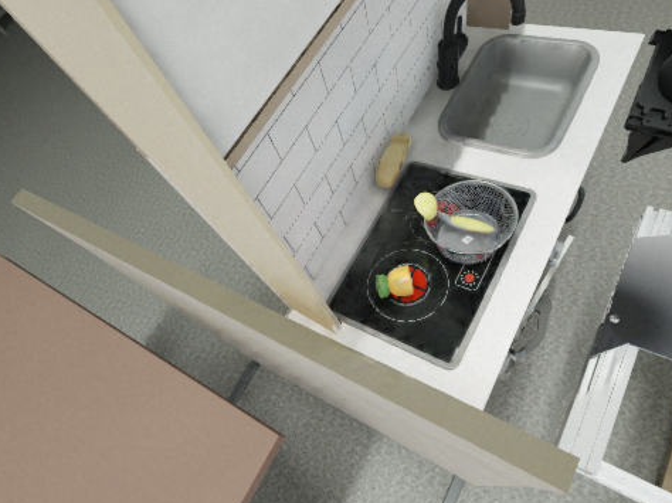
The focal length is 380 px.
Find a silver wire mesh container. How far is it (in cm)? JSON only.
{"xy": [465, 248], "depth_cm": 50.4}
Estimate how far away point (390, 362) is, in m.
0.47
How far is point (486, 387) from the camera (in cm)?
43.6
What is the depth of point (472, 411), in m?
0.30
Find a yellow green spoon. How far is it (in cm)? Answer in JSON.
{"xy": [423, 199], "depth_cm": 45.9}
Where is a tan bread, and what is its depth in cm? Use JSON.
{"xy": [399, 150], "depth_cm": 57.6}
